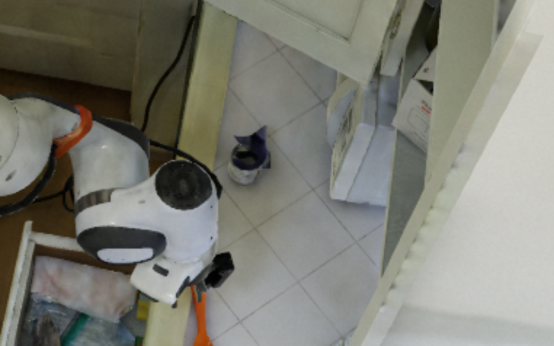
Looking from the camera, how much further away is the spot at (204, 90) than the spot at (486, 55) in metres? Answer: 0.68 metres
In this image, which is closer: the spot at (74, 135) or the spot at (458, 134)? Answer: the spot at (458, 134)
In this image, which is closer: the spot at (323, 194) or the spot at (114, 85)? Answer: the spot at (323, 194)
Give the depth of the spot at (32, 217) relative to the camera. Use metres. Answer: 3.33 metres
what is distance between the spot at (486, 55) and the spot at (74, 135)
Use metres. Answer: 0.51 metres
